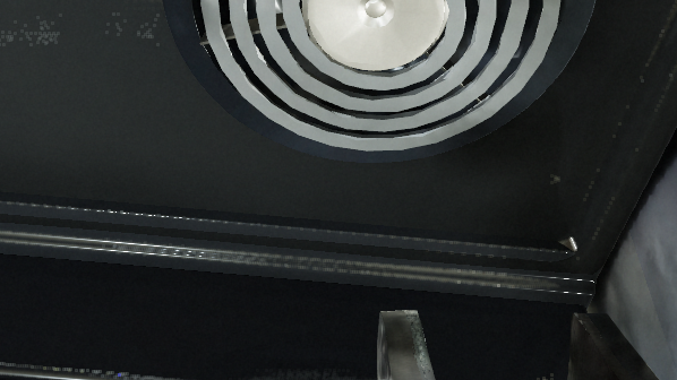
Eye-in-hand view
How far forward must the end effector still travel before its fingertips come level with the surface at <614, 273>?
~0.274 metres
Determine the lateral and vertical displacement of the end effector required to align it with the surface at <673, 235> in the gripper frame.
0.129 metres to the right; 0.040 metres down
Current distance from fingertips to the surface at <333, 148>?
~0.245 metres
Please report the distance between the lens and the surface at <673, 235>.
~0.388 metres
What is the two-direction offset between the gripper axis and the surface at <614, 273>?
0.122 metres to the right; 0.077 metres down
